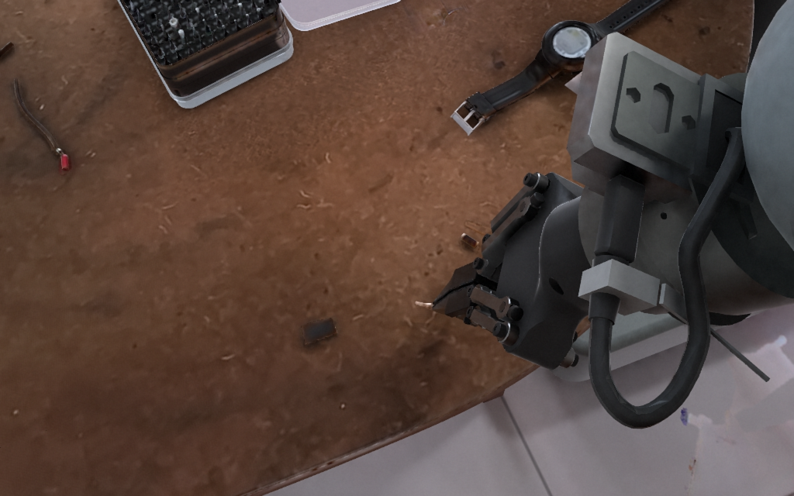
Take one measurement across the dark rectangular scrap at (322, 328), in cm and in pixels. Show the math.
Actual size ≈ 2.0 cm
Opposite edges: (303, 335), (334, 324)
Size in pixels = √((334 − 303)² + (335 − 324)²) = 33 px
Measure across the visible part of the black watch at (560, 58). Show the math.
Actual size ≈ 3.4 cm
Opposite edges: (543, 36), (573, 75)
Size in pixels = √((573 − 543)² + (75 − 36)²) = 49 px
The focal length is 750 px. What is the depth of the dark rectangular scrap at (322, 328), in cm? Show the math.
Distance from the camera = focal length × actual size / size in pixels = 750 × 2.0 / 33 = 45.5 cm
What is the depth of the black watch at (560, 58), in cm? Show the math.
Distance from the camera = focal length × actual size / size in pixels = 750 × 3.4 / 49 = 52.0 cm
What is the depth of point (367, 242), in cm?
48.2
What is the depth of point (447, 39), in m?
0.54
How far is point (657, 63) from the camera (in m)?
0.23
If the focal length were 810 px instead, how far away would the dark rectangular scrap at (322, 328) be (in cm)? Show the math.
Distance from the camera = focal length × actual size / size in pixels = 810 × 2.0 / 33 = 49.1 cm
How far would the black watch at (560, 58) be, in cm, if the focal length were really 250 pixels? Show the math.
Distance from the camera = focal length × actual size / size in pixels = 250 × 3.4 / 49 = 17.3 cm
